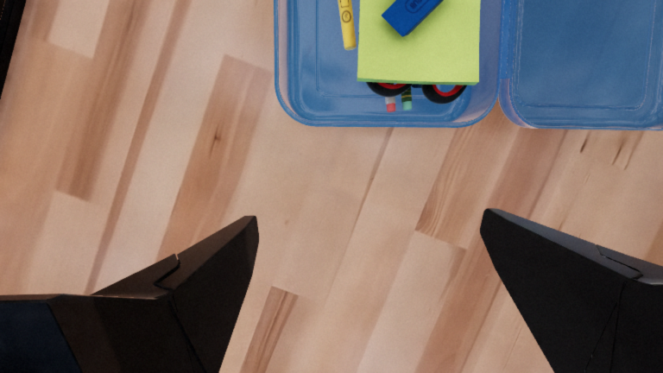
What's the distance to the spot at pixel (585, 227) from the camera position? Approx. 23.8 cm.
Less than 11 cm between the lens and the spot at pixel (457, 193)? No.
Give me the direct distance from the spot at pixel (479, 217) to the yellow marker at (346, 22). Approx. 17.1 cm.
